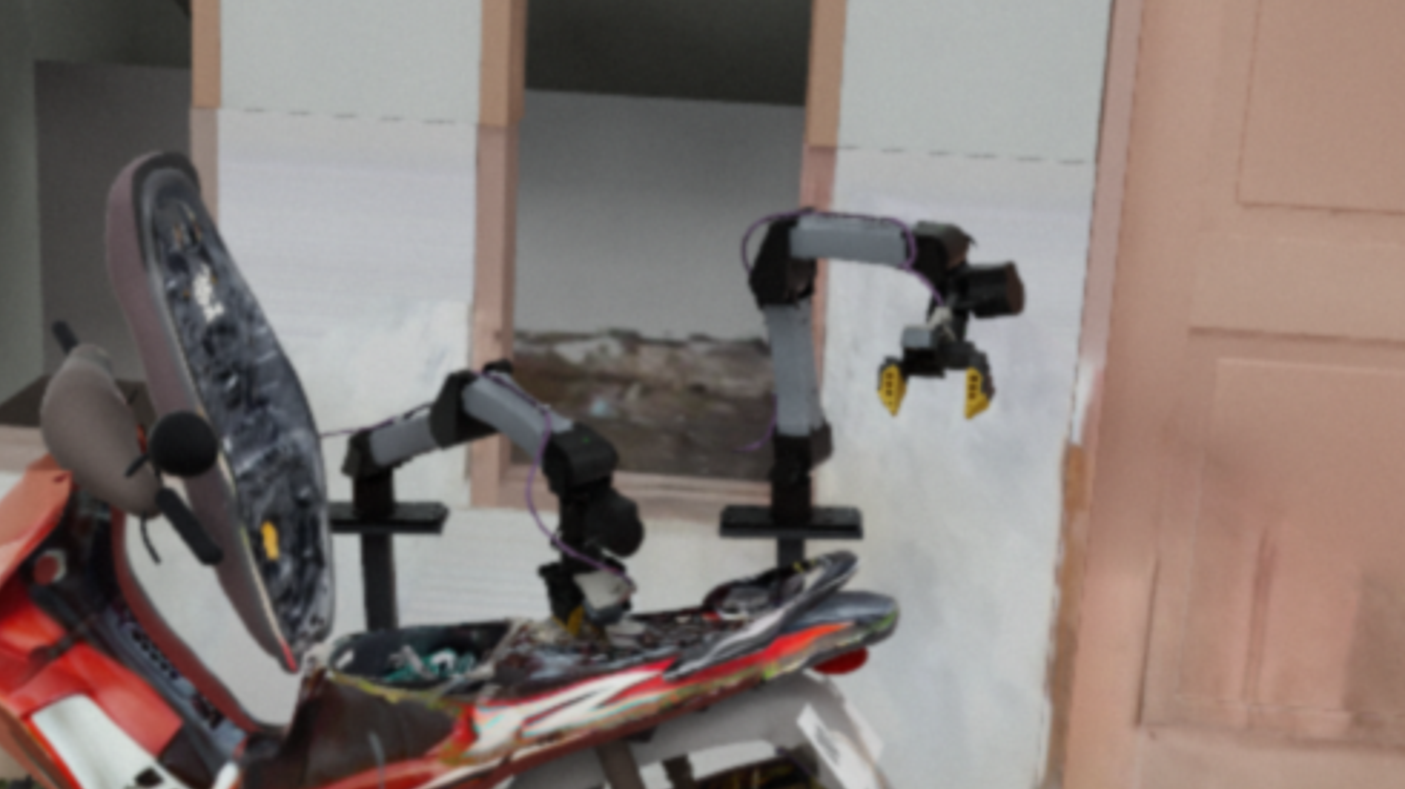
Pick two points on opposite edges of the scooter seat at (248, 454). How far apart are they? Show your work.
True span ≈ 69.8 cm
Edges: (142, 158), (316, 642)
Span in pixels = √((316 − 142)² + (642 − 158)²) = 514 px
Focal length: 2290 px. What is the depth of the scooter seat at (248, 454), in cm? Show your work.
Distance from the camera = focal length × true span / span in pixels = 2290 × 69.8 / 514 = 311.0 cm
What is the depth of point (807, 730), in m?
2.878
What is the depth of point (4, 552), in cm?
302.0
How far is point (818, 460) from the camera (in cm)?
331.0
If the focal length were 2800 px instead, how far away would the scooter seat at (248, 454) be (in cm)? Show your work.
Distance from the camera = focal length × true span / span in pixels = 2800 × 69.8 / 514 = 380.2 cm
